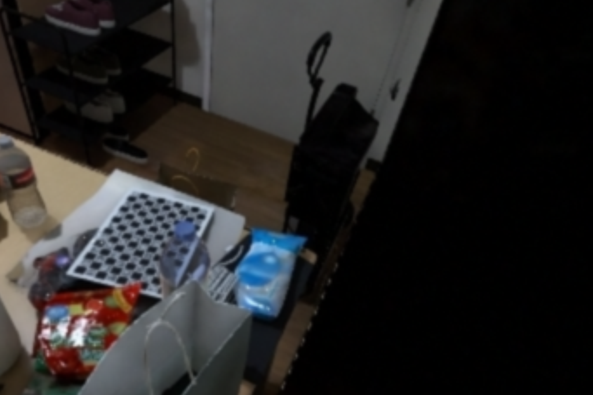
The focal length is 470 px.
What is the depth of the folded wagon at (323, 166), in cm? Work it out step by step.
True span ~ 21.8 cm
Edge pixels: (290, 161), (359, 172)
Apparent span = sqrt((359 - 290)**2 + (172 - 161)**2) = 70 px
Distance = focal length * true span / apparent span = 470 * 21.8 / 70 = 146.4 cm
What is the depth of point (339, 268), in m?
2.09
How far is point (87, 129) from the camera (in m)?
2.19
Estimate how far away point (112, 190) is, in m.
1.10
